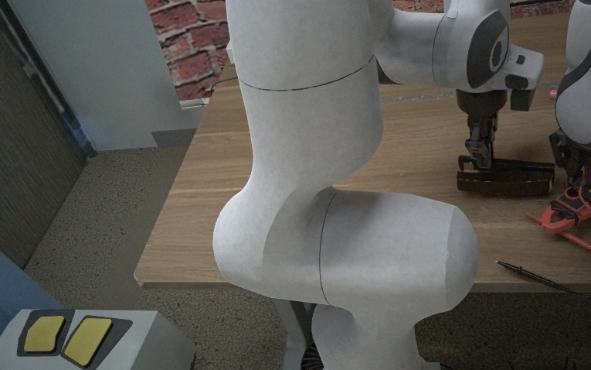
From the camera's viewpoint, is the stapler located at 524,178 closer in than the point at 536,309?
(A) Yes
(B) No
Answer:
(A)
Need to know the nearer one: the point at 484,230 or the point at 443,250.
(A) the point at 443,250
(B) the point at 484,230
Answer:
(A)
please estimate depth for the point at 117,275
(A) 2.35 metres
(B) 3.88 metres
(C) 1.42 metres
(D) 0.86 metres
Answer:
(A)
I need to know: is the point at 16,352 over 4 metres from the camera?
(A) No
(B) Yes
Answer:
(A)
